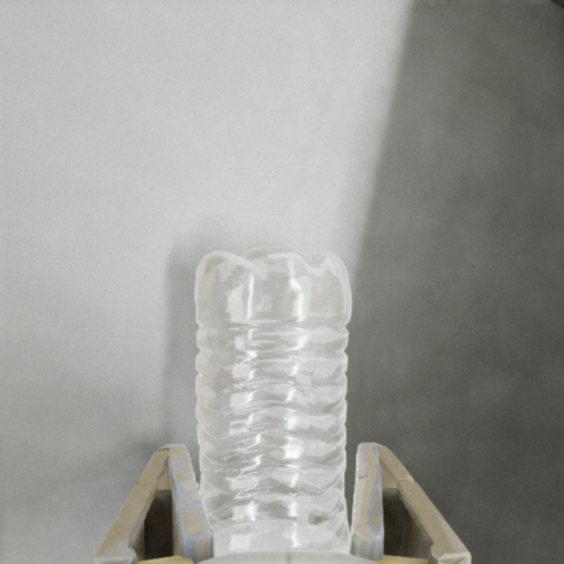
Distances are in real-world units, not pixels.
The spot at (39, 114) lies at a distance from the spot at (435, 142) of about 20.2 centimetres.
The range from the camera to the spot at (39, 114) is 20.4 centimetres.
The camera sees the spot at (435, 142) at a depth of 28.0 centimetres.
Along the camera's viewing axis, the spot at (434, 391) is 27.1 centimetres out.
